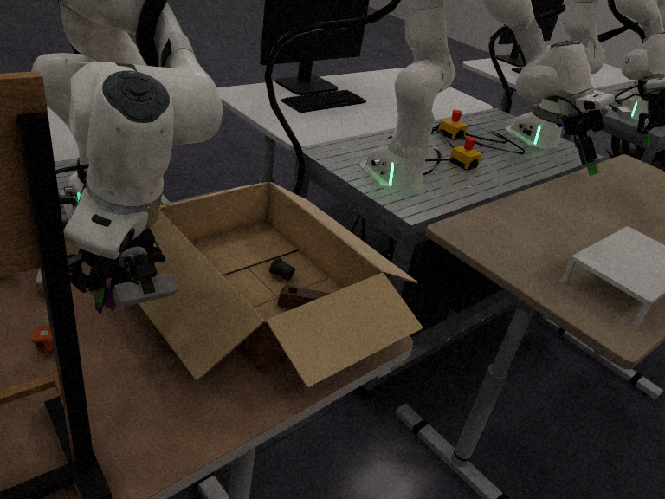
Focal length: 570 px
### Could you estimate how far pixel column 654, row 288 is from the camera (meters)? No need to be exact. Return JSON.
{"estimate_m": 1.3}

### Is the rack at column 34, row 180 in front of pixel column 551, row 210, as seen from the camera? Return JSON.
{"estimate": true}

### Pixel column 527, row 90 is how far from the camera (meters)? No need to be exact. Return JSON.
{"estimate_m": 1.5}

